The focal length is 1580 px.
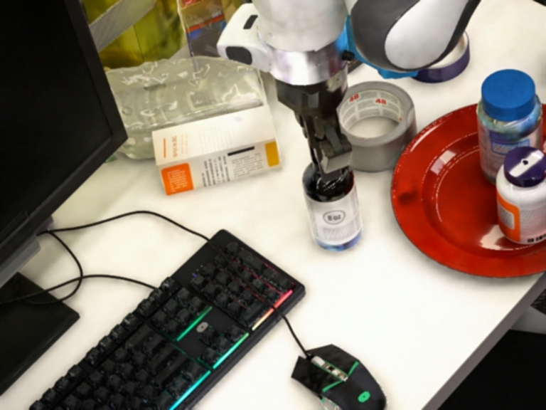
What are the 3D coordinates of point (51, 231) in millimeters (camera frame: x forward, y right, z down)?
(1879, -263, 32)

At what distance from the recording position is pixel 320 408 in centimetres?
167.8

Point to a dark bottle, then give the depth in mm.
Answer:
[324, 203], 1729 mm

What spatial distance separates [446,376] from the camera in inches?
66.06

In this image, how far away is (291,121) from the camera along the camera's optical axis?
1.938 m

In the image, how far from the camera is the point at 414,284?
5.769 ft

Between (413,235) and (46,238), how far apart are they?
1.446 feet

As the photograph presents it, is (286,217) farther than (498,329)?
Yes

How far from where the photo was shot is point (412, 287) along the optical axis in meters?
1.756

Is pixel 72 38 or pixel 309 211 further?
pixel 309 211

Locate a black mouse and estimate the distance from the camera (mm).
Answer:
[333,371], 1667 mm

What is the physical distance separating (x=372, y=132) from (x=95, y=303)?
39.3cm

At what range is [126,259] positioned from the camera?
1.843 meters

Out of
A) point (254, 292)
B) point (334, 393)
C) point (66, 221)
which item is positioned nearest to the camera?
point (334, 393)

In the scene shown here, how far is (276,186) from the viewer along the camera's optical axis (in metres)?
1.877

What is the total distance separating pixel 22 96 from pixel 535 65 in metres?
0.657

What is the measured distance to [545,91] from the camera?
74.99 inches

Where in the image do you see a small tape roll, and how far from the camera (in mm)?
(443, 74), 1929 mm

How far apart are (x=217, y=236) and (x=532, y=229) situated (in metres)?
0.358

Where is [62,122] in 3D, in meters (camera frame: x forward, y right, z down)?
(1.695, -0.226, -0.089)
